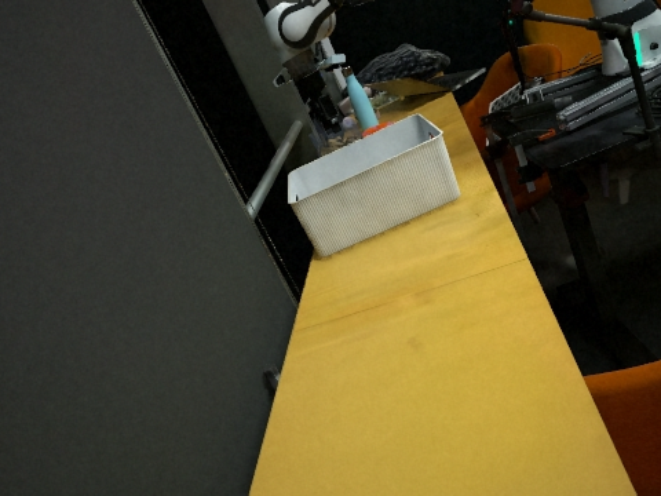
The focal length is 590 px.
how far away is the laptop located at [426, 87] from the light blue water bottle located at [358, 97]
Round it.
Around 29 centimeters.

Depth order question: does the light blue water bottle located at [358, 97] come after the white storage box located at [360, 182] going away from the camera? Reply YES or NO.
YES.

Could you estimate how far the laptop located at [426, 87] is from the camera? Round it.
Somewhere near 230 centimeters.

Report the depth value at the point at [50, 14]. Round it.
81 centimeters from the camera.

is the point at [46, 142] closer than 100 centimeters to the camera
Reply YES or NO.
YES.

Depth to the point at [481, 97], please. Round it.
Depth: 243 centimeters.

